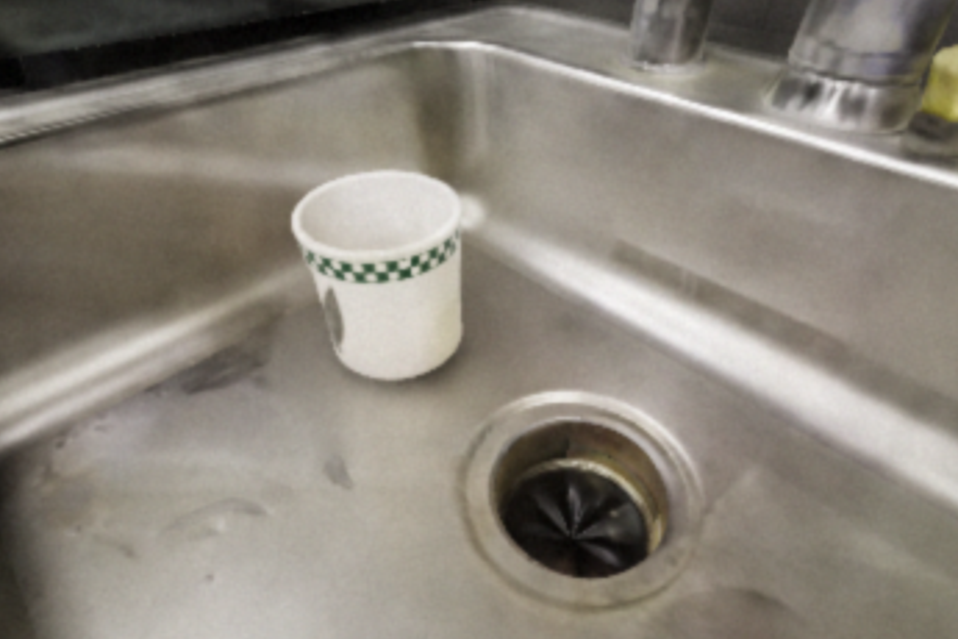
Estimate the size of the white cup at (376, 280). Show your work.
Real size ≈ 11.1 cm
Endpoints: (376, 172), (376, 377)
Size in the image = 377 - 172 = 205 px
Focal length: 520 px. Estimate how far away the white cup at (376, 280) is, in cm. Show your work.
Depth = focal length * real size / size in the image = 520 * 11.1 / 205 = 28.2 cm
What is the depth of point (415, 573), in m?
0.218
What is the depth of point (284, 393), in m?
0.283
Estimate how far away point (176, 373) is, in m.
0.288
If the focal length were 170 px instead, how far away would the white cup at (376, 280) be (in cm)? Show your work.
Depth = focal length * real size / size in the image = 170 * 11.1 / 205 = 9.2 cm
